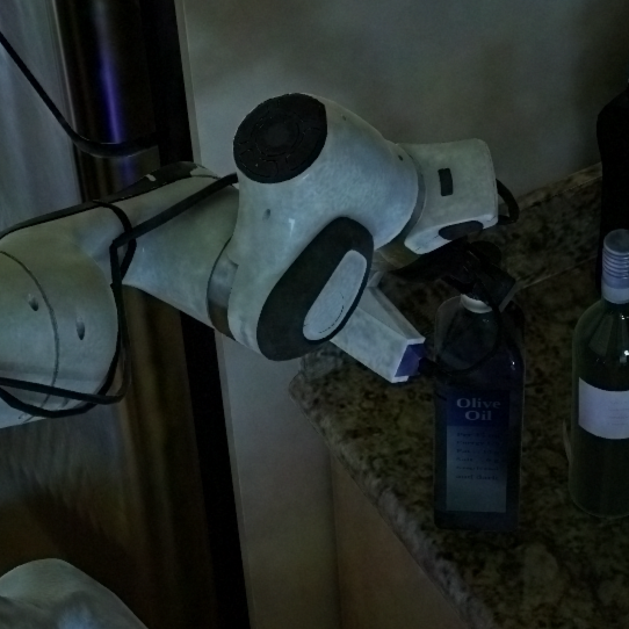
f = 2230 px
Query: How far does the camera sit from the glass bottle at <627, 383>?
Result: 1.88 meters
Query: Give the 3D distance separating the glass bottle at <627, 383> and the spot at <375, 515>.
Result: 0.40 meters
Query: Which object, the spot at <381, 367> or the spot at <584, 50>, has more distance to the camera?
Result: the spot at <584, 50>
